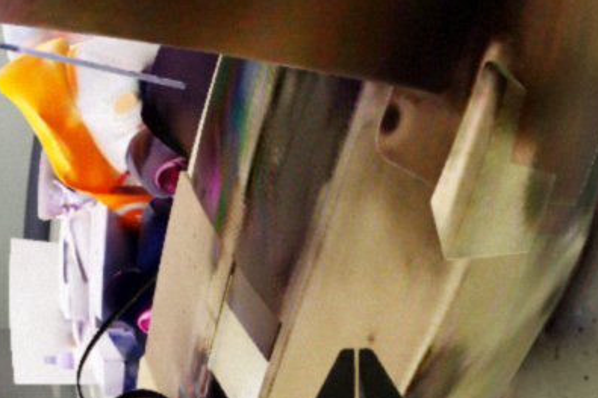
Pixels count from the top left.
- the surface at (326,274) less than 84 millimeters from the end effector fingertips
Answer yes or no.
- yes
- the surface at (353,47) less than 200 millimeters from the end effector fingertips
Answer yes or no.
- yes
